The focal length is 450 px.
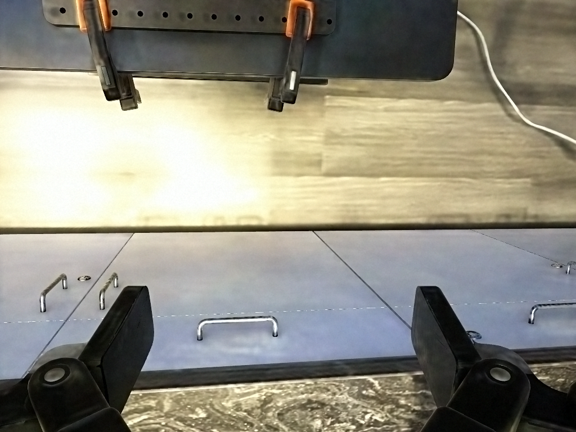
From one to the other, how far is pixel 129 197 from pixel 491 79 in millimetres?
1137

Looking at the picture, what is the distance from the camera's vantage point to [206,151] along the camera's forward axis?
1273 mm

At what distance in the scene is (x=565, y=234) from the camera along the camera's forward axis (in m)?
1.31

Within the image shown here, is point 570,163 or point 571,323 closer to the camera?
point 571,323

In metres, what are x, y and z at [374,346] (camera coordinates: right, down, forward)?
(0.113, 0.170, 0.586)

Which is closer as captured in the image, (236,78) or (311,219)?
(236,78)

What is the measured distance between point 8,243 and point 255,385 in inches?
33.55

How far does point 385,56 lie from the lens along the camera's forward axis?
528mm

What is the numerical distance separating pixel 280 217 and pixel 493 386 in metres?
1.25

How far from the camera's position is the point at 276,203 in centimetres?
133.4

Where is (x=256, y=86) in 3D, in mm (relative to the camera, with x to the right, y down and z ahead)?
(-89, -365, 1263)

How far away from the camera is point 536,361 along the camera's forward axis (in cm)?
53.6

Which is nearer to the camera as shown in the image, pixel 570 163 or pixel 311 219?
pixel 311 219

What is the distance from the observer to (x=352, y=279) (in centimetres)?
85.6

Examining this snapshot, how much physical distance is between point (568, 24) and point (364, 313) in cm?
125.7

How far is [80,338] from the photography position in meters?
0.58

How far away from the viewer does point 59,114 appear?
1194 mm
